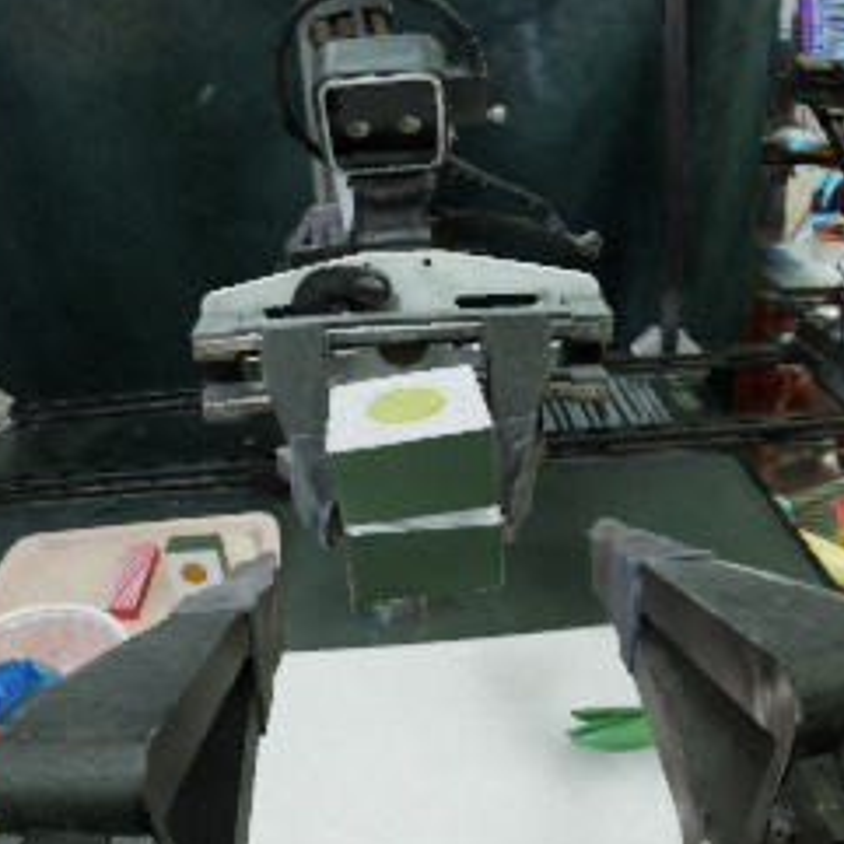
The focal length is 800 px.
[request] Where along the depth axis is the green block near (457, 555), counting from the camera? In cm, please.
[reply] 19.0 cm, roughly.
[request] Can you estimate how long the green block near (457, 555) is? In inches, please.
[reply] Roughly 1.4 in at its longest.
